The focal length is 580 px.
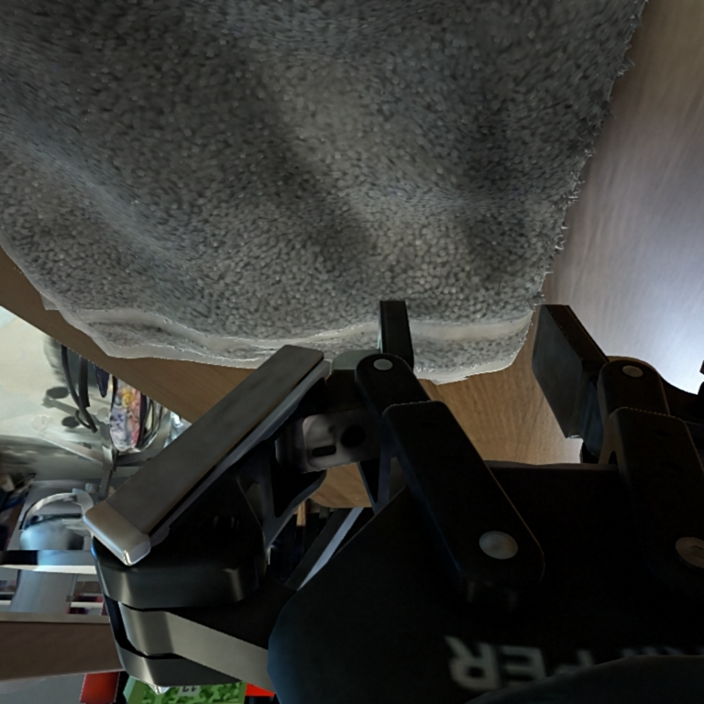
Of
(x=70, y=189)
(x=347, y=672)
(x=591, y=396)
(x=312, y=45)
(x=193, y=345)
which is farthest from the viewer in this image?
(x=193, y=345)

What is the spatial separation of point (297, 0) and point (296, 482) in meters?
0.09

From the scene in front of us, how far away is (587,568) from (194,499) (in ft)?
0.19

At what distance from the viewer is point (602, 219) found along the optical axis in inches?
6.90

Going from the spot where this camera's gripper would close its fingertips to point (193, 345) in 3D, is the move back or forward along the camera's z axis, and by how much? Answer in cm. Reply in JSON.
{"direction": "forward", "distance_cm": 3.9}

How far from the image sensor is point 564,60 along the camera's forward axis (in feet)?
0.35

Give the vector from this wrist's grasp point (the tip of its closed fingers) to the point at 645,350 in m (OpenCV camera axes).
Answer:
(0.095, 0.006, 0.083)

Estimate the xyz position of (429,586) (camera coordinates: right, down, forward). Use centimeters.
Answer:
(1.0, 3.1, 7.7)

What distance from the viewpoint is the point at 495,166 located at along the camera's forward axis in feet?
0.44

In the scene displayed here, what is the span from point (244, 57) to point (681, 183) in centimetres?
12.3

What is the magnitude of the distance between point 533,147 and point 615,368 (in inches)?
2.08

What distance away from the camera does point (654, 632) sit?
0.07m

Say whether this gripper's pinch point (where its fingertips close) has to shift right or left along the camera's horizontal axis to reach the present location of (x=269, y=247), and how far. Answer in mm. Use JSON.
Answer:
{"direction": "left", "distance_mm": 58}

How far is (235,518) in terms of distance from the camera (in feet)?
0.28

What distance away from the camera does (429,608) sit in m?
0.07

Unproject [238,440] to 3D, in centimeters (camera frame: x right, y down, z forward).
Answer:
(-1.9, 1.5, 9.5)

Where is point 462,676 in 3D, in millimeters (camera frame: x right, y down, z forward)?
(13, 37, 66)

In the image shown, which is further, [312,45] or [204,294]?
[204,294]

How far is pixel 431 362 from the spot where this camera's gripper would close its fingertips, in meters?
0.04

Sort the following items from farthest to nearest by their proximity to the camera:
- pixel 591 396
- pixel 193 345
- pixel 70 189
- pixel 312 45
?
pixel 193 345, pixel 70 189, pixel 591 396, pixel 312 45

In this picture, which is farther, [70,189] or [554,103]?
[70,189]

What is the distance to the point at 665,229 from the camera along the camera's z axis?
7.04 inches

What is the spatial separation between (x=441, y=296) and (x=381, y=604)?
12.1cm

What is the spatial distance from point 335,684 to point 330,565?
0.02 m

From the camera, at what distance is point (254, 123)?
127mm

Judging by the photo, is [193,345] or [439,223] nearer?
[439,223]

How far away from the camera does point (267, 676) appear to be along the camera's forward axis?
78mm
